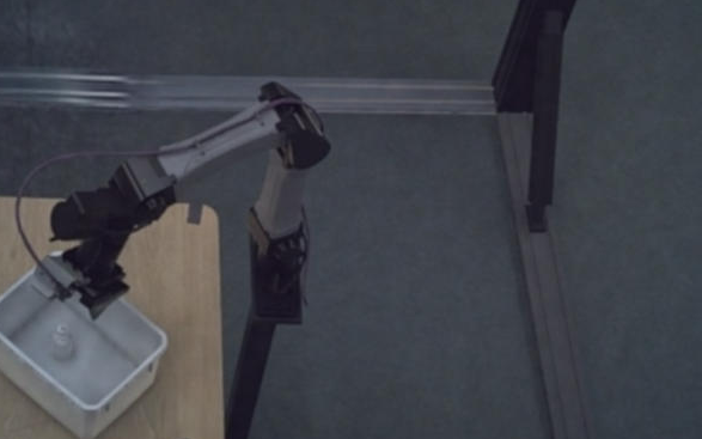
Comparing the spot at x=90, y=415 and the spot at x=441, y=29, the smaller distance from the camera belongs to the spot at x=90, y=415.
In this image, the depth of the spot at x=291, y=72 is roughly 14.3 feet.
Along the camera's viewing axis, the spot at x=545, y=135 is 13.6 feet out.
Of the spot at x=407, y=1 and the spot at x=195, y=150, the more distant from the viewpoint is the spot at x=407, y=1.
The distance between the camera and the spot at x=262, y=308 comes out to 10.8 feet.
